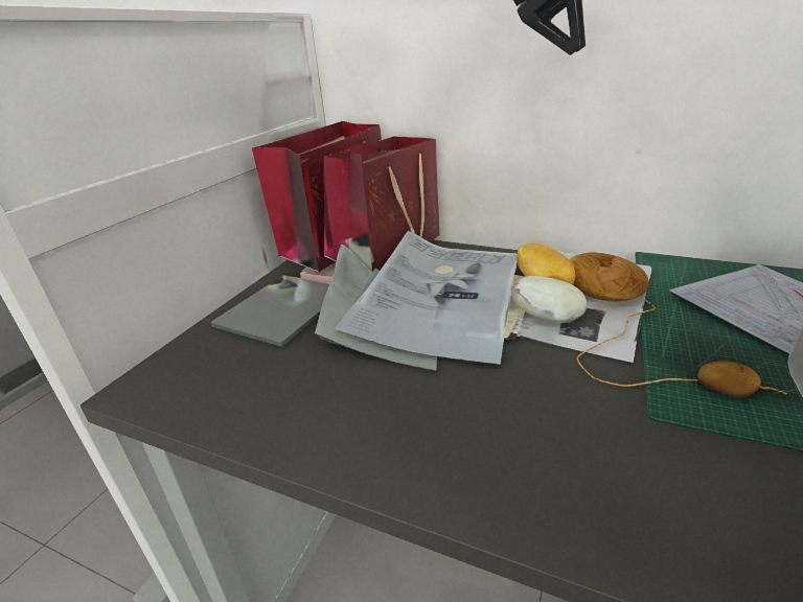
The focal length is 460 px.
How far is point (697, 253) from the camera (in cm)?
81.9
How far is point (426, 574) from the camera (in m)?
1.08
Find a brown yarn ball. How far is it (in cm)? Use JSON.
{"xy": [626, 278], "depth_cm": 67.3}
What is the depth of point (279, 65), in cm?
82.0
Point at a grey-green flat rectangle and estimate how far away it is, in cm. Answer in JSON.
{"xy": [285, 311], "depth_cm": 70.1}
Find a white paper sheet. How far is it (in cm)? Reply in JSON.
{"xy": [586, 331], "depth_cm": 63.2}
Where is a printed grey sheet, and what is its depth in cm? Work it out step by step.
Position in the image: (413, 320)
Edges: (371, 283), (508, 311)
Apparent span = √((508 − 371)² + (311 − 283)²) = 140 px
Actual span ≈ 20.9 cm
Depth = focal length × actual span ÷ apparent span = 460 × 20.9 ÷ 140 = 68.7 cm
